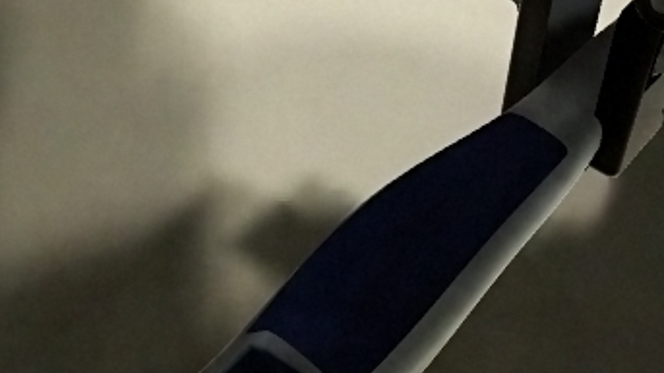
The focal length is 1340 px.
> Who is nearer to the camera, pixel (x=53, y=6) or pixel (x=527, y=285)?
Going with pixel (x=527, y=285).
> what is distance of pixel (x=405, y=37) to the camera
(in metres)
0.374 m.
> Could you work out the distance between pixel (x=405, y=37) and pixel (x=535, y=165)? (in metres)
0.148 m or so.
